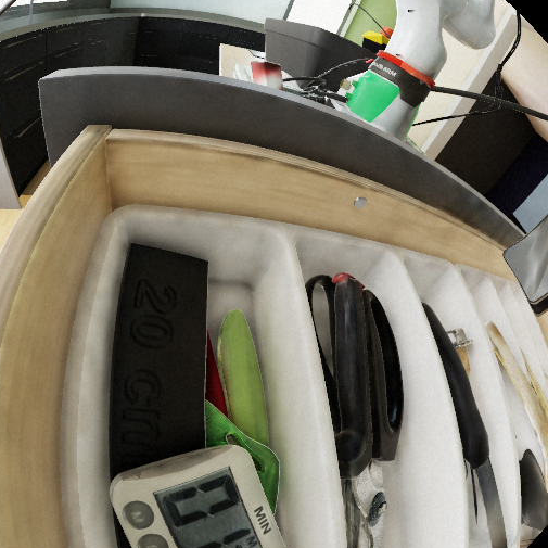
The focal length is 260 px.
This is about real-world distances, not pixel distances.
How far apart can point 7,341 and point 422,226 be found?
0.23 metres

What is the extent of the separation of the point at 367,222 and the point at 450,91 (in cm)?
89.2

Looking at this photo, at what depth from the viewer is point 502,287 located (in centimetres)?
28.6

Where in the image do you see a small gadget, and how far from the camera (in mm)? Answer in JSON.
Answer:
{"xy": [166, 509], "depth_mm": 62}

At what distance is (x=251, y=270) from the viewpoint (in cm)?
16.6

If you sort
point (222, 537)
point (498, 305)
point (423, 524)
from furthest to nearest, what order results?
point (498, 305)
point (423, 524)
point (222, 537)

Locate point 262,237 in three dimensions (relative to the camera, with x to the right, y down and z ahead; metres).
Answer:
(-0.007, -0.021, 0.148)

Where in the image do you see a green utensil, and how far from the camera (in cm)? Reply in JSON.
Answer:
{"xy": [247, 407], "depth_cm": 12.2}

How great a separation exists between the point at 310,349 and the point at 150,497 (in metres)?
0.09

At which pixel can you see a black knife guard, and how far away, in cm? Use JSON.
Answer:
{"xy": [174, 418], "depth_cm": 9.6}

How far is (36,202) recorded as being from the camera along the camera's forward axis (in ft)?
0.19

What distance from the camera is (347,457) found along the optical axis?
90 mm

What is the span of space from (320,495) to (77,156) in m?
0.16

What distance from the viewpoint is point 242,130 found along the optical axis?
0.376 ft

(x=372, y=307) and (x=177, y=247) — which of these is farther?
(x=372, y=307)

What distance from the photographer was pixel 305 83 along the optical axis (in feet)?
1.74

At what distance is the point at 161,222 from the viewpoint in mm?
126

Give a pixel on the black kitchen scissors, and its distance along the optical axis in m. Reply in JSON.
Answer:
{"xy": [368, 438], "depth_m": 0.103}

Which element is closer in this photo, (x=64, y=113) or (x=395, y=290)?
(x=64, y=113)

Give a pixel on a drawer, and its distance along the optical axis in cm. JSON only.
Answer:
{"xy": [278, 144], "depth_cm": 12.4}

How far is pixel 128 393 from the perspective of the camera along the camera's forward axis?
90mm

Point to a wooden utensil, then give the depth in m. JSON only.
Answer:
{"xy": [515, 376], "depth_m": 0.174}

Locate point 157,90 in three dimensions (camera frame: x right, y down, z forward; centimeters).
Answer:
(-4.9, -8.2, 8.8)
